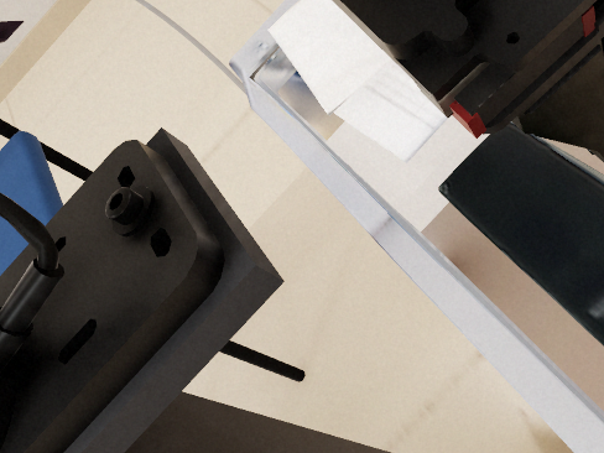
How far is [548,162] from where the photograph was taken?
0.628 feet

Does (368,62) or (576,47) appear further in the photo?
(368,62)

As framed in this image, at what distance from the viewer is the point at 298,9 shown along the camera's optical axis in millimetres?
266

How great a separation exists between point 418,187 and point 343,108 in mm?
42

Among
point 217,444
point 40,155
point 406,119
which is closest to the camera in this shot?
point 406,119

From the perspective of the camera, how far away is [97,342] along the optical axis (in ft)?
0.554

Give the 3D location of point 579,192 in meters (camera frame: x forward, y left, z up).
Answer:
(0.179, -0.084, 0.010)

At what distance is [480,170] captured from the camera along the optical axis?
8.30 inches

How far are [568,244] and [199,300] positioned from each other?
0.347 ft

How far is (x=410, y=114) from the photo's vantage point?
21.0cm

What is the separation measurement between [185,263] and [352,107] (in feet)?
0.323

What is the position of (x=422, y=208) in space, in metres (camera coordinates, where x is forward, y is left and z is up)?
(0.226, -0.045, 0.007)

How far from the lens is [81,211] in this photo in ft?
0.667

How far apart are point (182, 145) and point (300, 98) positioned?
0.296ft

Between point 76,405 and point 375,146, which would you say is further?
point 375,146

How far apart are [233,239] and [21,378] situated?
0.237ft

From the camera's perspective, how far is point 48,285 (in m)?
0.170

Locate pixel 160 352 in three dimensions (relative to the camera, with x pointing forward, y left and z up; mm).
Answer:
(168, 37, -33)

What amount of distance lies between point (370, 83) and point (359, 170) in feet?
0.109

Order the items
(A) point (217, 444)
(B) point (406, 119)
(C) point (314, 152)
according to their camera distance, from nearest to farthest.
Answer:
1. (B) point (406, 119)
2. (C) point (314, 152)
3. (A) point (217, 444)

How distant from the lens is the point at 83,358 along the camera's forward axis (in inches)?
6.66

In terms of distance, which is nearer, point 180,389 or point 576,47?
point 576,47

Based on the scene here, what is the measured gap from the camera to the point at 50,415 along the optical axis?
16.7 centimetres
